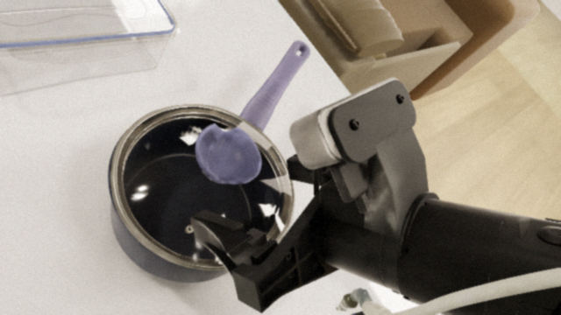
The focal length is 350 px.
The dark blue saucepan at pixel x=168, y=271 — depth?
31.2 centimeters

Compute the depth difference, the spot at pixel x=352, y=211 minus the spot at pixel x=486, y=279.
3.9 centimeters

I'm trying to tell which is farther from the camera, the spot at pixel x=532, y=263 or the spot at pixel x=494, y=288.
the spot at pixel x=532, y=263

